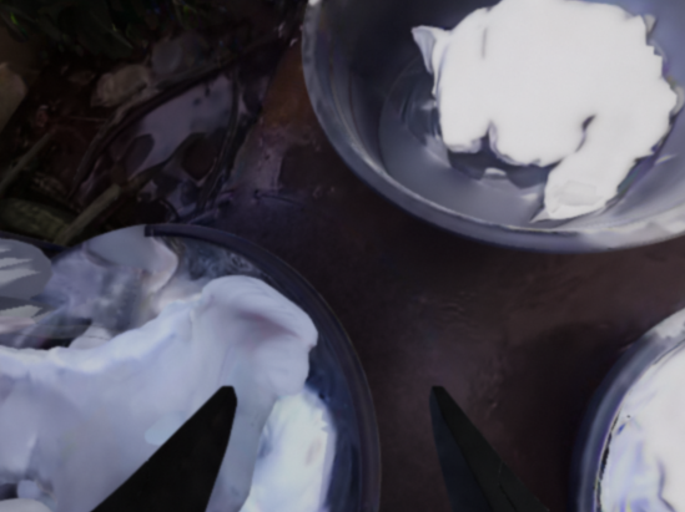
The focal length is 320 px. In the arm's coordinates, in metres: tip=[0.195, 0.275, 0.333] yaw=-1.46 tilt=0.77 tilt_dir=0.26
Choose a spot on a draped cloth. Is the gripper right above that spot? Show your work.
Draped cloth: pixel (6, 282)
Going straight down, the gripper lands at: (384, 356)
Offset right in the picture ≈ -0.303 m
Offset up in the picture ≈ 0.070 m
Picture right, in the arm's axes = (cos(yaw), sin(yaw)) = (cos(-1.46), sin(-1.46)) = (0.111, -0.994)
Picture up, in the arm's axes = (-sin(yaw), cos(yaw)) = (0.994, 0.111)
Move = offset right × picture right + offset up × picture up = -0.303 × (0.111, -0.994) + 0.070 × (0.994, 0.111) = (0.036, 0.309) m
Goal = tip + move = (0.195, 0.275) + (0.036, 0.309) = (0.231, 0.584) m
Distance to move = √(0.036² + 0.309²) = 0.311 m
Lined up (within 0.02 m)? 0.311 ≥ 0.02, so no
